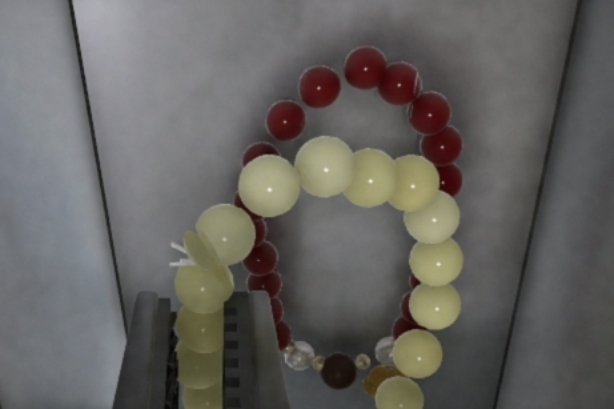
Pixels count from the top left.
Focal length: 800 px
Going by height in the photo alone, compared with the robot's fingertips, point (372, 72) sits higher.
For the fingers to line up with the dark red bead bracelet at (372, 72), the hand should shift 0.031 m to the right.
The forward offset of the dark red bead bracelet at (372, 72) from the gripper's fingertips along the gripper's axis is 0.036 m.
